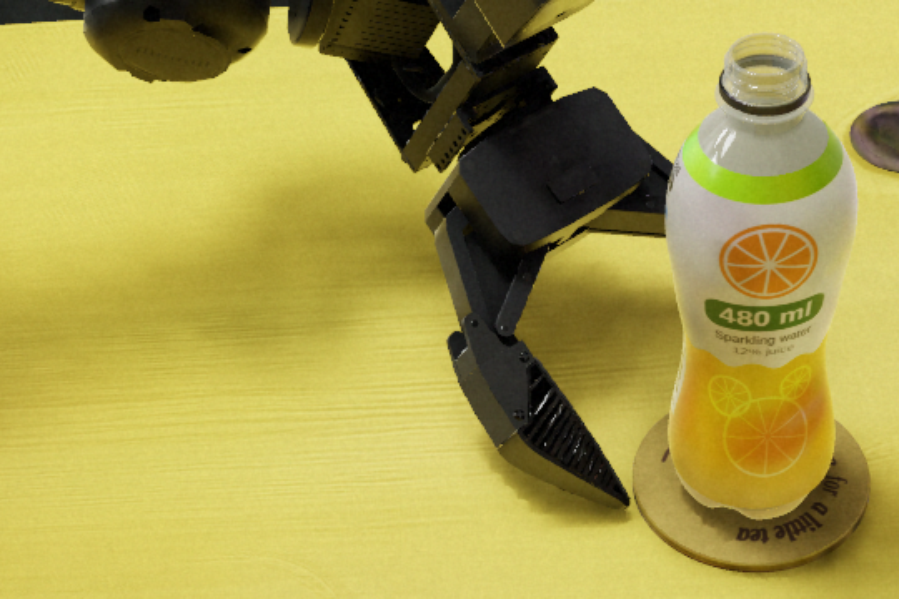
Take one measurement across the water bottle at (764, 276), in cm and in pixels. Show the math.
Actual size ≈ 6.0 cm
Edge pixels: (673, 276), (843, 276)
Apparent size = 843 - 673 = 170 px
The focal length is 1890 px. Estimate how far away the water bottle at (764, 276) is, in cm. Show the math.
Distance from the camera = focal length * actual size / apparent size = 1890 * 6.0 / 170 = 66.7 cm
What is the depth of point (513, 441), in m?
0.753
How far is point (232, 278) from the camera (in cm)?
89.4
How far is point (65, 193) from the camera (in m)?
0.954
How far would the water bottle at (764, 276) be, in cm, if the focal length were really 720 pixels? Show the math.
Distance from the camera = focal length * actual size / apparent size = 720 * 6.0 / 170 = 25.4 cm
